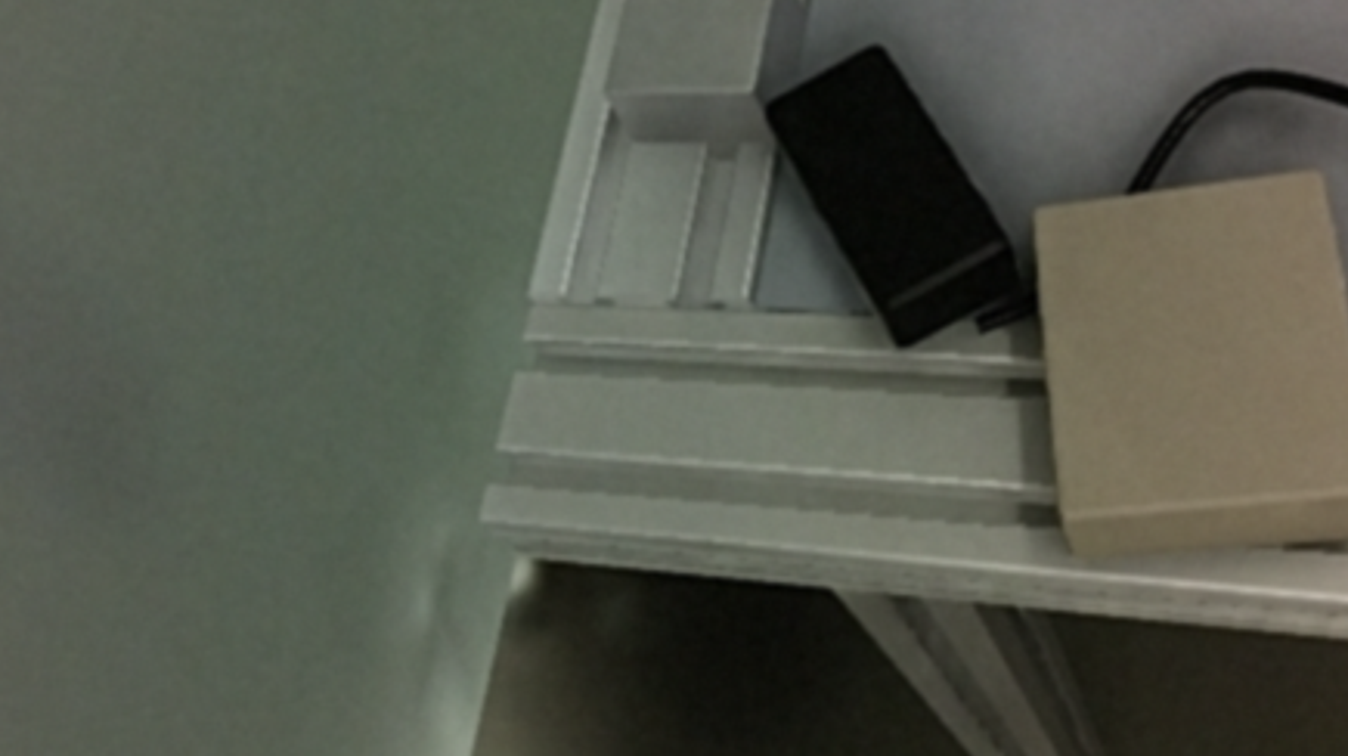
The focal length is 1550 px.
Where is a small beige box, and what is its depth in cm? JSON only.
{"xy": [1253, 426], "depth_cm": 30.0}
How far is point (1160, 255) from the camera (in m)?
0.321
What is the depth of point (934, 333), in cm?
35.6
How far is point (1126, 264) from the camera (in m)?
0.322
